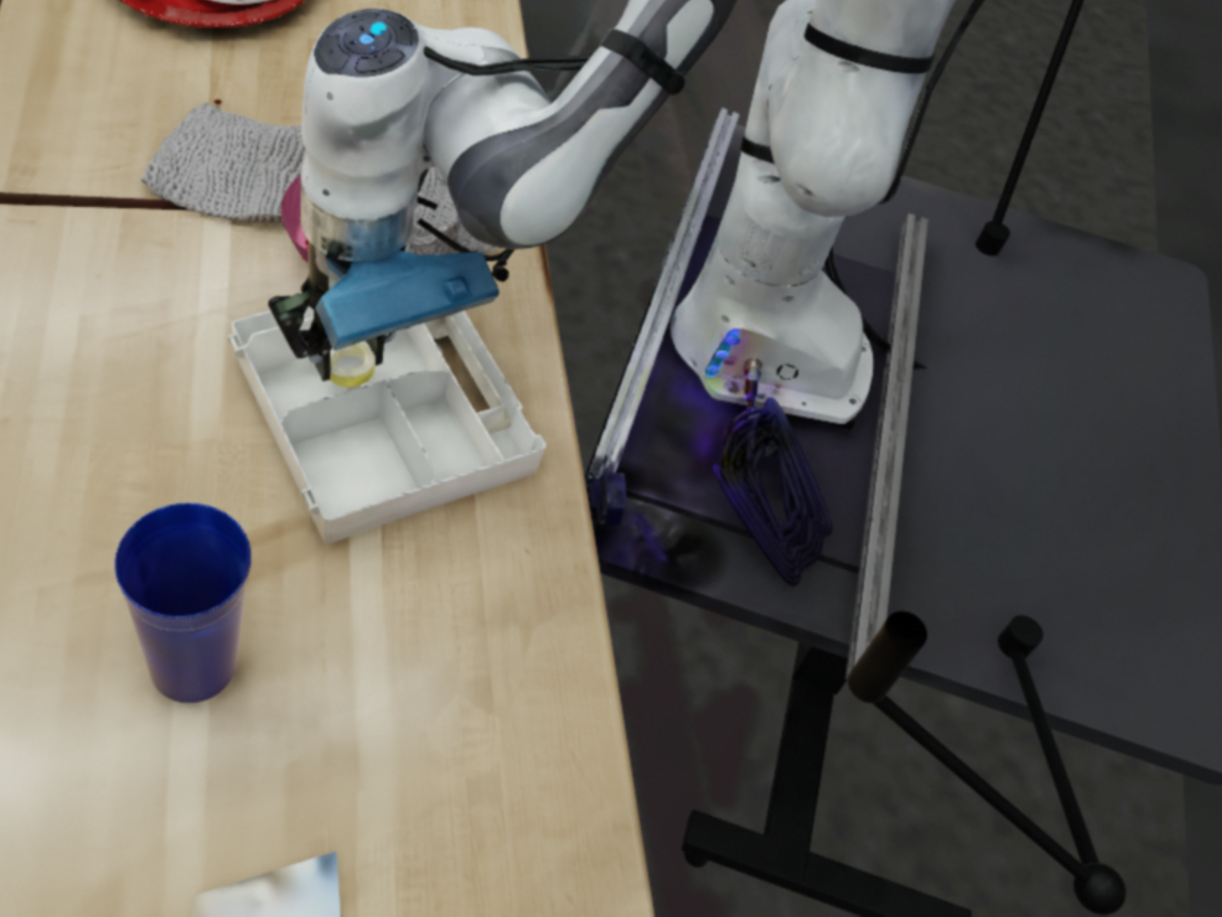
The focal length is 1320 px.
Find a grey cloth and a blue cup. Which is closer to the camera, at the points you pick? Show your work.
Grey cloth: pixel (236, 181), depth ≈ 131.8 cm
Blue cup: pixel (184, 624), depth ≈ 86.4 cm
Compare the depths: 86.4 < 131.8
Closer: blue cup
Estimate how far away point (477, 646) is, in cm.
103.9
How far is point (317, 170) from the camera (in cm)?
95.5
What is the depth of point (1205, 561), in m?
1.381
